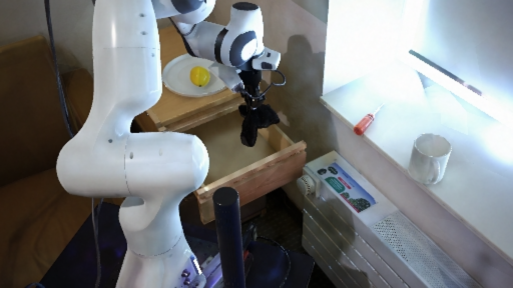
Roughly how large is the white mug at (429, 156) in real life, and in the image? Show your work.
Real span: about 13.3 cm
Opposite edges: (422, 183), (435, 134)
Span in the image = sqrt((435 - 422)^2 + (183 - 134)^2) = 51 px
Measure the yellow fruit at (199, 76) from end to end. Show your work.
Real span: about 7.1 cm
Opposite edges: (191, 69), (206, 83)
Span in the image = sqrt((206 - 191)^2 + (83 - 69)^2) = 21 px
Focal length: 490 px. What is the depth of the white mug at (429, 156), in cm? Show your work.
Distance from the camera = focal length * real span / span in the image = 490 * 13.3 / 51 = 127.8 cm
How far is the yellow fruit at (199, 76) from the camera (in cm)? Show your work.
Distance from the camera = focal length * real span / span in the image = 490 * 7.1 / 21 = 165.7 cm
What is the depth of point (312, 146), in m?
1.763
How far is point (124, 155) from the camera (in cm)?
78.7
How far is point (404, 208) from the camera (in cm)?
140.8
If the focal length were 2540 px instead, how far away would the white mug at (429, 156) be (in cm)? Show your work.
Distance from the camera = focal length * real span / span in the image = 2540 * 13.3 / 51 = 662.4 cm
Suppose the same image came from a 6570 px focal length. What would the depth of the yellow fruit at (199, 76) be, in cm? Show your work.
Distance from the camera = focal length * real span / span in the image = 6570 * 7.1 / 21 = 2221.3 cm
